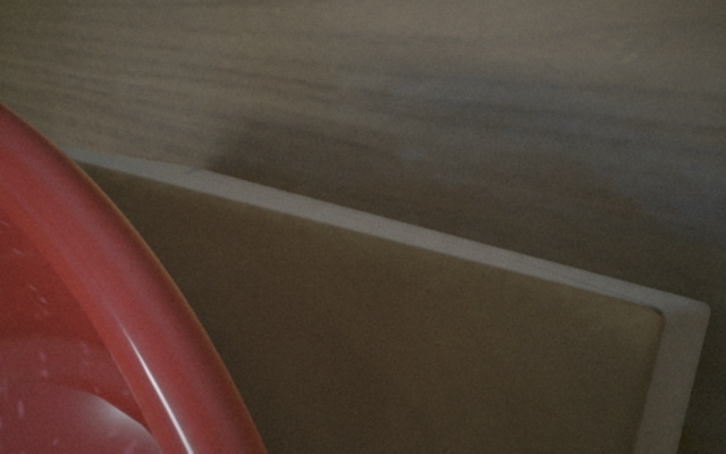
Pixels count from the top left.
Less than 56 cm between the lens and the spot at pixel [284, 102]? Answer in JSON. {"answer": true}
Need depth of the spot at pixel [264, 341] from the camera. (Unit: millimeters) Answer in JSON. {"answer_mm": 117}
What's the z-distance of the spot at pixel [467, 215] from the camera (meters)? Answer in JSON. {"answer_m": 0.196}
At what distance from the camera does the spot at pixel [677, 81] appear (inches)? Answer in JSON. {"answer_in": 6.9}
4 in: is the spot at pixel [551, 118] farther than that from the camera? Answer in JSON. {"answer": true}
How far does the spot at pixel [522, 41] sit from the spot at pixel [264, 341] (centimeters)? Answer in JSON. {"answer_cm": 11.3}
